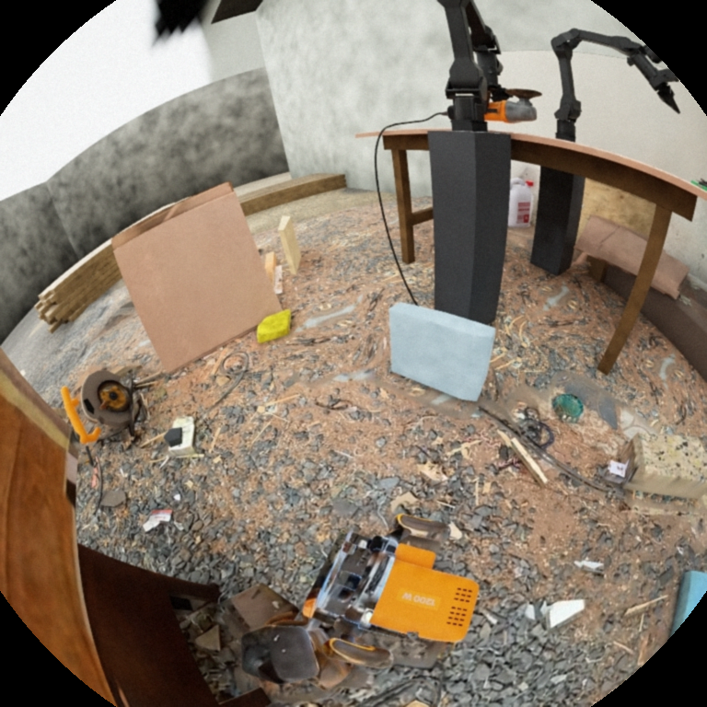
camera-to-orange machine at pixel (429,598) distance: 29cm.
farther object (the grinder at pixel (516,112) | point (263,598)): The grinder at pixel (516,112).
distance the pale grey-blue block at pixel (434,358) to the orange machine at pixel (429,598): 48cm.
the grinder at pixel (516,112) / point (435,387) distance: 77cm.
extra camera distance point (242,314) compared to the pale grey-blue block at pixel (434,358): 33cm.
